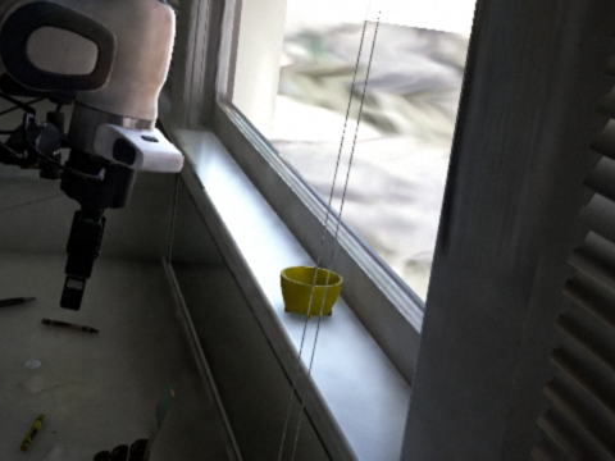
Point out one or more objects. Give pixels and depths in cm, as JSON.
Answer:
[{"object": "pen", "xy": [19, 300], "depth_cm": 164.8}]

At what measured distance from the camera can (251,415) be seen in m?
1.183

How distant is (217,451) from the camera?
4.180ft

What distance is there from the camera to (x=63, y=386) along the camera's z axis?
1.391m

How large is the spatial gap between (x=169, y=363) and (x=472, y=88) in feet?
3.230

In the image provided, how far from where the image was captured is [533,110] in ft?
1.792

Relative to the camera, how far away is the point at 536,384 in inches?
21.85

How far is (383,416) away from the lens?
77.3 centimetres

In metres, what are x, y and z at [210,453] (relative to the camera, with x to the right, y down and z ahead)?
(-0.120, 0.277, 1.266)

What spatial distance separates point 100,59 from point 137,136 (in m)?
0.088

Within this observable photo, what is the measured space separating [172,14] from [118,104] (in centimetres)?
10.9

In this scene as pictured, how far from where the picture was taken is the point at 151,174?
1.901m

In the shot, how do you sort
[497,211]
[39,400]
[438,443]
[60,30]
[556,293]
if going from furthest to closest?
[39,400], [60,30], [438,443], [497,211], [556,293]

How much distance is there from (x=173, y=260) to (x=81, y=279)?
2.572 feet

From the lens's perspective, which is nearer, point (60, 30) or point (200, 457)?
point (60, 30)

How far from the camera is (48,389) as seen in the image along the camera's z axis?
1373 millimetres

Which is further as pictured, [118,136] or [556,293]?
[118,136]

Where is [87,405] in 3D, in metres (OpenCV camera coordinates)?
(-0.291, 0.231, 1.346)
